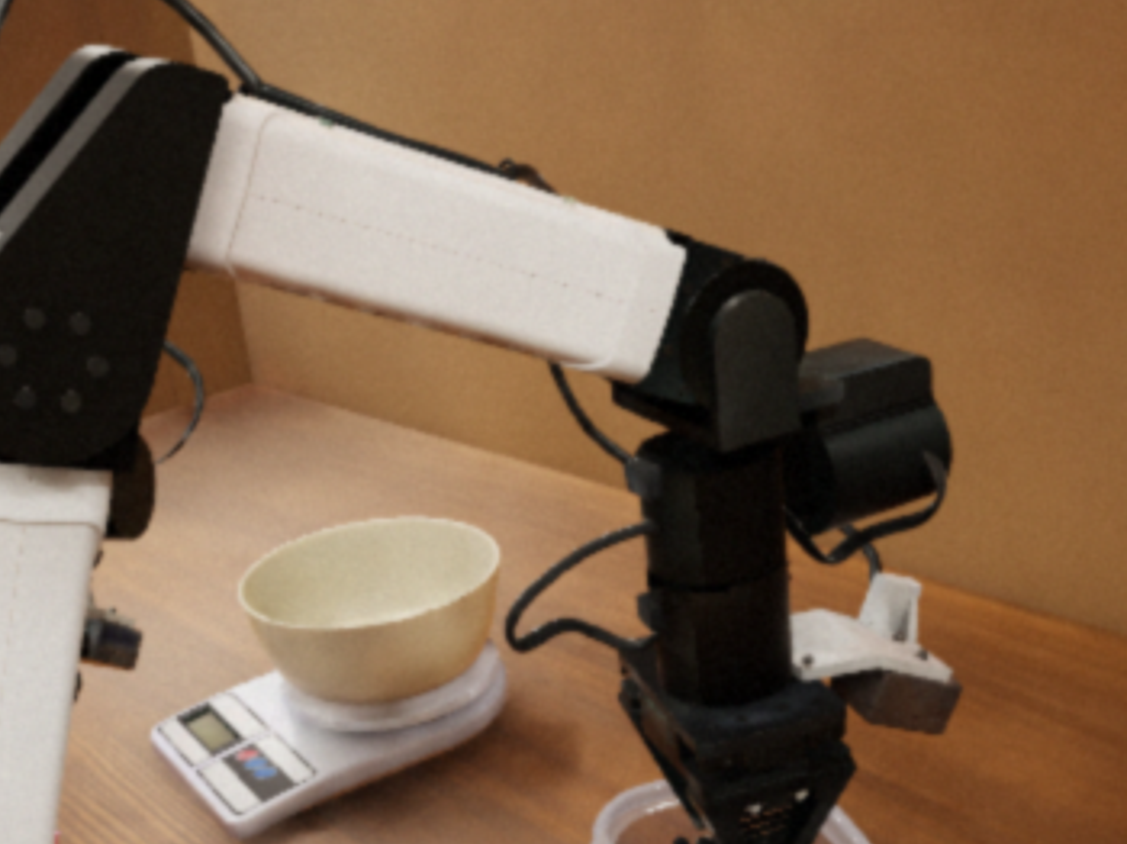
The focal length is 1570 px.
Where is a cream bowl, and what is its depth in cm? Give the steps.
Pixel: (352, 607)
Endpoints: (245, 612), (495, 612)
Size in the image = 495 - 245 = 250 px
Real size: about 16.3 cm
Depth = focal length * real size / size in the image = 1570 * 16.3 / 250 = 102.4 cm
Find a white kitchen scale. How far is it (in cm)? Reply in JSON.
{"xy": [275, 745], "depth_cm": 97.8}
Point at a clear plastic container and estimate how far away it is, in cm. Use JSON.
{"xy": [648, 819], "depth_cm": 77.9}
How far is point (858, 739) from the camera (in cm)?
93.6
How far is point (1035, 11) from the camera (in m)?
0.906
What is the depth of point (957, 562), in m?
1.094
